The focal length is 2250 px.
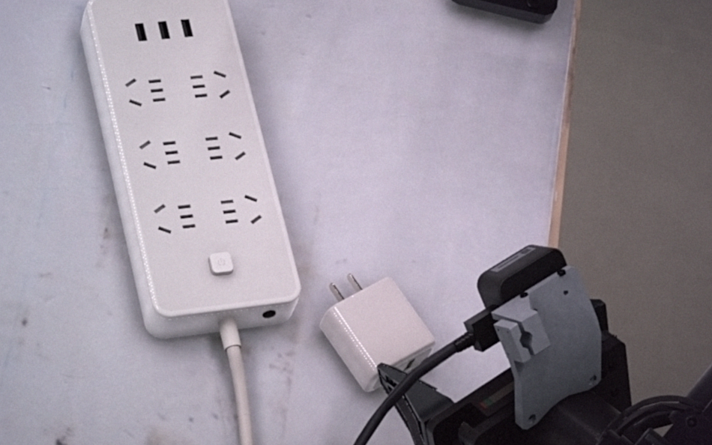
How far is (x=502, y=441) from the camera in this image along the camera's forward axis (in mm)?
1143

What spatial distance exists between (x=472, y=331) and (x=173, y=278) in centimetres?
21.3

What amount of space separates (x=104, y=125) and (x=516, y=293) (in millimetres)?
311

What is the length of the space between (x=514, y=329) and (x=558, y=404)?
0.077 metres

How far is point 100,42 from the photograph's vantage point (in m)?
1.319

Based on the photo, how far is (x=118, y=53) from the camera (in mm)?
1318

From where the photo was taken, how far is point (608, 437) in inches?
40.96

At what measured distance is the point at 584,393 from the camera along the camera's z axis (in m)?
1.154

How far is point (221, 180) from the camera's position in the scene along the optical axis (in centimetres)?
129.3

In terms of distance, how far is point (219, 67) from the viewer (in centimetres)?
132.9

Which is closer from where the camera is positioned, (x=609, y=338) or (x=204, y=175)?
(x=609, y=338)

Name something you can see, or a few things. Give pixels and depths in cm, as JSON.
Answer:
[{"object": "white power strip", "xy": [196, 279], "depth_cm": 125.9}, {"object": "white wall charger plug", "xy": [390, 336], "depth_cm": 127.1}]

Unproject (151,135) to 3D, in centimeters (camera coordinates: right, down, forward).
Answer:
(-11.8, -5.0, 129.6)

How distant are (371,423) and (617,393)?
0.159m

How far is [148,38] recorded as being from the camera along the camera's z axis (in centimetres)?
132.7

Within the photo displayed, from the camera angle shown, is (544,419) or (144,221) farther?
(144,221)

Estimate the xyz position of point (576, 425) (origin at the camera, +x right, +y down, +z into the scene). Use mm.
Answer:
(111, 102, 1133)
